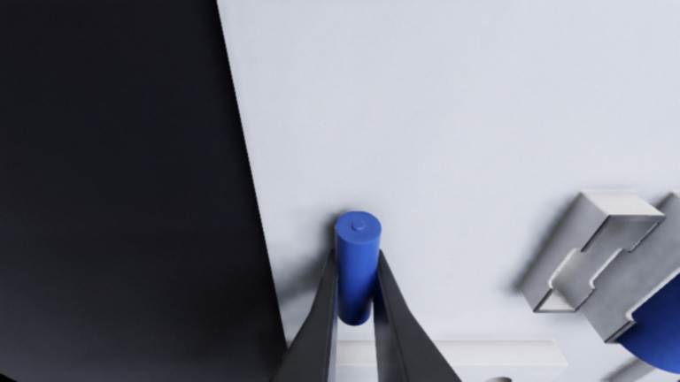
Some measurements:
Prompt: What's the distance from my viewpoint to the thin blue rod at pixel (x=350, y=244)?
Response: 0.083 metres

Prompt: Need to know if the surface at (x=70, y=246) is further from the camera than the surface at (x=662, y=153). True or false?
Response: true

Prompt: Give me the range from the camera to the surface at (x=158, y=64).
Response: 0.077 metres

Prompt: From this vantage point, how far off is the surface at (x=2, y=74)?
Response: 0.078 metres

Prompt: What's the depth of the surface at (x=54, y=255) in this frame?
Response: 0.122 metres

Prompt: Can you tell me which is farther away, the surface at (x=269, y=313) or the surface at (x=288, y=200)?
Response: the surface at (x=269, y=313)

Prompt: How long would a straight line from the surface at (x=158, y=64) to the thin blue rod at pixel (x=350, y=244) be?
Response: 0.074 metres

